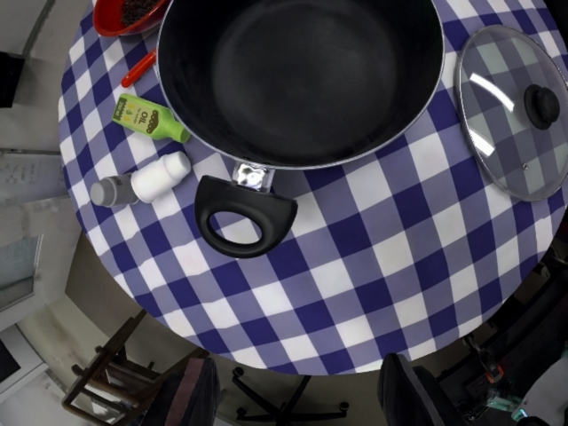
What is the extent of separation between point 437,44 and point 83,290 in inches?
81.17

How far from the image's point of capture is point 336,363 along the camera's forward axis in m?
0.324

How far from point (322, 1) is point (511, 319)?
537mm

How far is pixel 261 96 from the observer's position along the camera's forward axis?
0.275 metres

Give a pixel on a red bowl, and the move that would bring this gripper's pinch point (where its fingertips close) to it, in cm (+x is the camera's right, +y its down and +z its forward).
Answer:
(102, 21), offset (-27.6, -34.1, 16.3)

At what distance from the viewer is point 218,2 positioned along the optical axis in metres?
0.219

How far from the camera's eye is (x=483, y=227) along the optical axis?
10.35 inches

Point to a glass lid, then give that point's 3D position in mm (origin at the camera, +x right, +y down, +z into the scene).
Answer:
(526, 153), at (298, -72, 213)

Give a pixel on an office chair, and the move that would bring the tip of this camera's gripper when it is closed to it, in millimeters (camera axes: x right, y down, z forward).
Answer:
[276,416], offset (-46, 1028, 1004)

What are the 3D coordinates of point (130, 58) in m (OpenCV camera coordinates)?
(-0.231, -0.233, 0.293)

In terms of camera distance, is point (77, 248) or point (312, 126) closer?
point (312, 126)

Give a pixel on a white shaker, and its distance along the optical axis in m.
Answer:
(170, 167), 0.272 m

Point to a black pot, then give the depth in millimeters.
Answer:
[384,64], 248 millimeters

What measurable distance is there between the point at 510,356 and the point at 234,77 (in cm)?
58.5

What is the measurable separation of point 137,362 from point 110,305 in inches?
18.31

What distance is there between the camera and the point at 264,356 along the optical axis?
13.35 inches

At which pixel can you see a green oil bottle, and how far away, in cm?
[158,128], 27.5 cm

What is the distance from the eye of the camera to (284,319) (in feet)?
1.059

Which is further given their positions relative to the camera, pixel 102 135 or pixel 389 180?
pixel 102 135

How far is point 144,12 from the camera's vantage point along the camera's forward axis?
26.1cm

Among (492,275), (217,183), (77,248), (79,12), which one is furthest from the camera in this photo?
(77,248)

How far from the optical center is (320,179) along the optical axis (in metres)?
0.286

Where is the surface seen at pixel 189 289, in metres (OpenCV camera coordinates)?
(-0.133, 0.108, 0.337)
